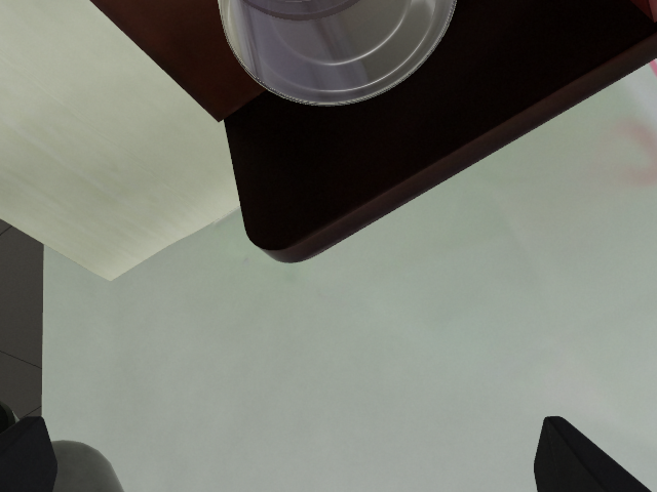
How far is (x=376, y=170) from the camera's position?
0.266 meters

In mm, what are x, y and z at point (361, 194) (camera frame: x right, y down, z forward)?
(13, -20, 264)

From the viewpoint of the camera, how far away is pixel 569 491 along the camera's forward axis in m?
0.107

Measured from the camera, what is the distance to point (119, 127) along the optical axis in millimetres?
662

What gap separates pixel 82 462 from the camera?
1.269 ft

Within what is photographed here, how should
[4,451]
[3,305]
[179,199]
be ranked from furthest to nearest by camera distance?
[3,305], [179,199], [4,451]

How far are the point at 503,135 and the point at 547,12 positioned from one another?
0.054 m

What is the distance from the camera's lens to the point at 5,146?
2.135ft

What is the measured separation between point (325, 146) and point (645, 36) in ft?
0.422

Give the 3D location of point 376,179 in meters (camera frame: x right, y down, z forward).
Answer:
(0.019, -0.026, 0.263)

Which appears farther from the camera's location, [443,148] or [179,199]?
[179,199]

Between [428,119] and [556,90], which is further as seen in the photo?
[428,119]

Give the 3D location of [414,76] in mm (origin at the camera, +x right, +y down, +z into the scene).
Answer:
(36, -71, 282)

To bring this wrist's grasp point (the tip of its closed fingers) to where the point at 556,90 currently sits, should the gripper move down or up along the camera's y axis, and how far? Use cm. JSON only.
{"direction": "up", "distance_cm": 9.1}

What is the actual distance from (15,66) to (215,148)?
200 millimetres

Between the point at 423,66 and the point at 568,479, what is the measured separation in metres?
0.208

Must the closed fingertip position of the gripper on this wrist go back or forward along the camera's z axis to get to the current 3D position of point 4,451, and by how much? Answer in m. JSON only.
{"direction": "back", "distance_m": 0.018}

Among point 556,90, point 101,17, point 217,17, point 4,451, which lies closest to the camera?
point 4,451

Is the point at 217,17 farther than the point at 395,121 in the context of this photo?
Yes

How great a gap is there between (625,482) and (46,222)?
0.728 meters

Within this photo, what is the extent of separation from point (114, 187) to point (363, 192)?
1.684 feet

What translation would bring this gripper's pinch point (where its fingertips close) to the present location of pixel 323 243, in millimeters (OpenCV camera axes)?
(4, -37, 149)

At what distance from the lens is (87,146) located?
670mm

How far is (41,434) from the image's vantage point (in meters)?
0.119

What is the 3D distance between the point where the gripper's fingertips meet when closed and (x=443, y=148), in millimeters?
156

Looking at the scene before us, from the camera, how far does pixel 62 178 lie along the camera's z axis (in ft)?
2.273

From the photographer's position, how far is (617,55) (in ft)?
0.756
